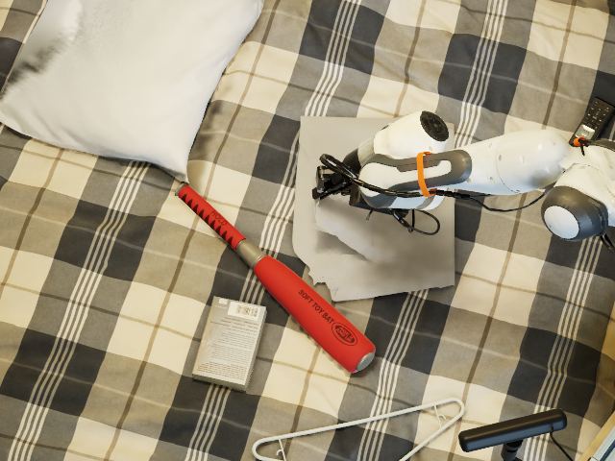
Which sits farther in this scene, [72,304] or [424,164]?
[72,304]

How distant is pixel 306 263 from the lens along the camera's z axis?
4.523m

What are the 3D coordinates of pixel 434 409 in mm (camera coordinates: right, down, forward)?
(247, 347, 4403)

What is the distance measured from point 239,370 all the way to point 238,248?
0.263m

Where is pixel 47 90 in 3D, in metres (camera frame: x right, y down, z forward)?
(-0.526, -0.283, 4.596)

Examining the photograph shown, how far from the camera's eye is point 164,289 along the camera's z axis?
4.485 meters

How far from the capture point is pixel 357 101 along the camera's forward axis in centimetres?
471.5

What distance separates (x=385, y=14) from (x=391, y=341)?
2.456 ft

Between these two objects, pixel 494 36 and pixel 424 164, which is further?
pixel 494 36

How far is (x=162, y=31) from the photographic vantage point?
181.06 inches

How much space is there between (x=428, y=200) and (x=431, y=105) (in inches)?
20.83

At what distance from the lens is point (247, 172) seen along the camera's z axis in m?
4.628

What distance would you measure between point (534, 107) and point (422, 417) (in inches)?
29.21

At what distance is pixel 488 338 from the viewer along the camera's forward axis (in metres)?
4.455

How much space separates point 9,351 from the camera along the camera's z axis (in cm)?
440.6

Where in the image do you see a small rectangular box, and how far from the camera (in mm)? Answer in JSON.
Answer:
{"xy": [242, 327], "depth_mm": 4440}

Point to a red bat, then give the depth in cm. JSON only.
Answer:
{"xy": [352, 352], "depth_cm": 438.4}

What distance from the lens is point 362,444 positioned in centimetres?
434.4

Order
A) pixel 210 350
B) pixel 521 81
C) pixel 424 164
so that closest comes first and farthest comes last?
pixel 424 164, pixel 210 350, pixel 521 81
